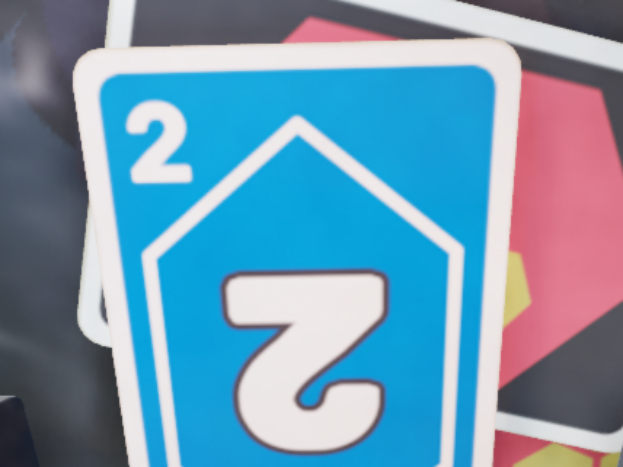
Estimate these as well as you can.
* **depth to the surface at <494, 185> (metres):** 0.083
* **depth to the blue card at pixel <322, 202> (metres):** 0.084
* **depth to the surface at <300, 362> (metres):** 0.090
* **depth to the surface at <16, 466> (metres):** 0.071
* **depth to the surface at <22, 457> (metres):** 0.072
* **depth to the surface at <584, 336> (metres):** 0.089
